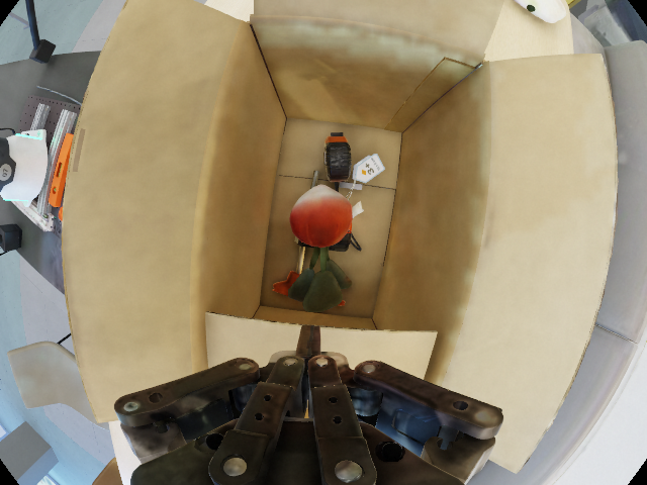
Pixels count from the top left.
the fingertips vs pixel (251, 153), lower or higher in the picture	Lower
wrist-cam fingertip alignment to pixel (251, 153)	Left by 7 cm, up by 13 cm
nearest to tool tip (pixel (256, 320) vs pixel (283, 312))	Pixel (256, 320)
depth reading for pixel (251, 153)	26 cm
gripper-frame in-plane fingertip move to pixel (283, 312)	Left by 6 cm, down by 10 cm
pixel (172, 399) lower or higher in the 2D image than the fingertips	Lower
